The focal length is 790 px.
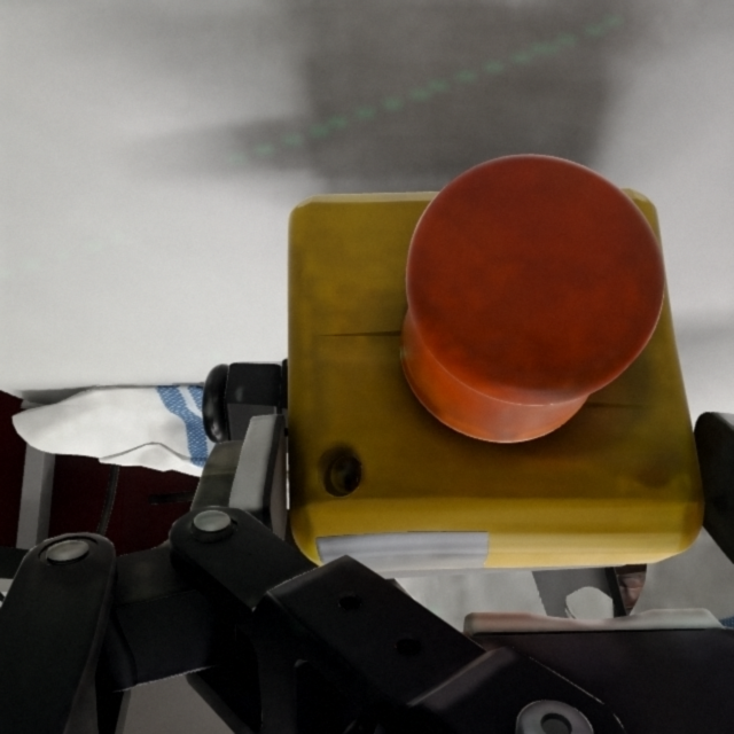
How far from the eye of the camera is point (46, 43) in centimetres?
15.6

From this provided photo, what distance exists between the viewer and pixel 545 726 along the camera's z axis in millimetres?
68

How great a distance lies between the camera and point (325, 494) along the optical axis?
0.467ft

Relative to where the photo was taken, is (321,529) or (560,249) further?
(321,529)

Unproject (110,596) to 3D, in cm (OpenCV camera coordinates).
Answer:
(-3.2, 2.9, 10.0)

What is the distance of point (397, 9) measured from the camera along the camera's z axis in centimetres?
15.0

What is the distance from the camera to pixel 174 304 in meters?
0.28

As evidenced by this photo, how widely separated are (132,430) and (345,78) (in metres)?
0.27

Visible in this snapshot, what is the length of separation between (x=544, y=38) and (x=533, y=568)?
118 mm

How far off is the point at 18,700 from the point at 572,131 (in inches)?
6.49

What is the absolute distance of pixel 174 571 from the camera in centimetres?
10.8

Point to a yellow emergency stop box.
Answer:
(531, 373)

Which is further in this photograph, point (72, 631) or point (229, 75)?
point (229, 75)

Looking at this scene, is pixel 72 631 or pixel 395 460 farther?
pixel 395 460

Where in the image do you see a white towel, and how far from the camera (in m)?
(122, 420), 0.382 m

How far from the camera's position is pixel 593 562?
0.16 meters

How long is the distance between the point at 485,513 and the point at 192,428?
0.863ft

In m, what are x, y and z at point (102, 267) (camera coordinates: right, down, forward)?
(-0.084, -0.031, 0.250)

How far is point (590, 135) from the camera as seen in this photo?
7.52 inches
